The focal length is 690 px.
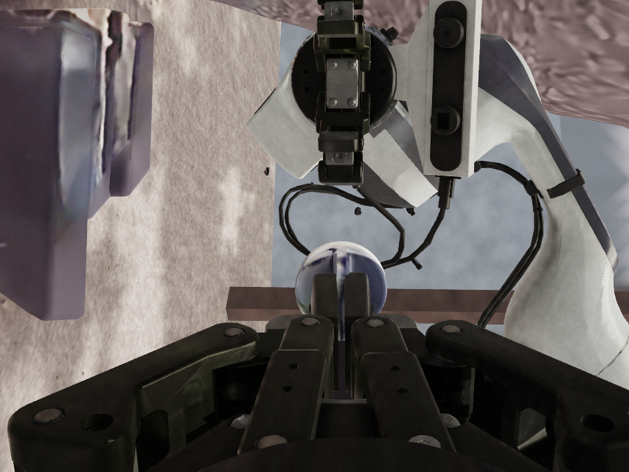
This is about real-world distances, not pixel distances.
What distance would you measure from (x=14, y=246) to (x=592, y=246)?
85.0 cm

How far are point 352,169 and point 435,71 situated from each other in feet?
0.467

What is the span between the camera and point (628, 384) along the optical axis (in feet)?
1.982

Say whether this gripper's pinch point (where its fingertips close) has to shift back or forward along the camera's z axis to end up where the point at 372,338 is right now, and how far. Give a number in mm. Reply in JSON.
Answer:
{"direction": "back", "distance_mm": 55}

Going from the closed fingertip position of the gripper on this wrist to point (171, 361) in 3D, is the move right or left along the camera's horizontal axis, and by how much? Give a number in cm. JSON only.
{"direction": "left", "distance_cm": 3.9}

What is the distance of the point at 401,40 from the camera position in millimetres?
1221

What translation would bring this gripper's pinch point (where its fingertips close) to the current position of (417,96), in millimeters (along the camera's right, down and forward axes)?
(71, -128, 311)

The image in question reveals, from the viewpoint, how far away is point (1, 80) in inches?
43.23

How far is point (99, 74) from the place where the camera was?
1.196m

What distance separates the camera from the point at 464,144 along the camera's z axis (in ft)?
1.697

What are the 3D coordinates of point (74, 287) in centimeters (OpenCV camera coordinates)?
(-38.1, 8.2, 109.9)

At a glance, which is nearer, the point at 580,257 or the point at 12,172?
the point at 580,257

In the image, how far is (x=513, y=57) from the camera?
58.2cm

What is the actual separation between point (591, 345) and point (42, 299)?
2.646 ft

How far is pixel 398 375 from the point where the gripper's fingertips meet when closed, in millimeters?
80

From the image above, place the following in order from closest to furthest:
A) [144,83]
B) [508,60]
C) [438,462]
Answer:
[438,462]
[508,60]
[144,83]

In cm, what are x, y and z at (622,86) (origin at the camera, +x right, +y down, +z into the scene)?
(55.5, -26.9, 121.8)

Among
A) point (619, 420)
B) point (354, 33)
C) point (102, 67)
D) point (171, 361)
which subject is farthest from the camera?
point (102, 67)

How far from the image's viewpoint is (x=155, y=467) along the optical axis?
11.9cm

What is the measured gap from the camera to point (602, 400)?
0.428 ft

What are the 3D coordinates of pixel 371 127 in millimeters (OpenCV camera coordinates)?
(45, -86, 544)

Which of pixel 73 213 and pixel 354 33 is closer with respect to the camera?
pixel 354 33

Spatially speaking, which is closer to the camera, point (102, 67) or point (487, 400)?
point (487, 400)

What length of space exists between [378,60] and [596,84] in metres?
0.890

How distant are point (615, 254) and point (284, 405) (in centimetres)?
56.0

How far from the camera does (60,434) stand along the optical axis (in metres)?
0.123

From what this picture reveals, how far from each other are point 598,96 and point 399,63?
2.841 ft
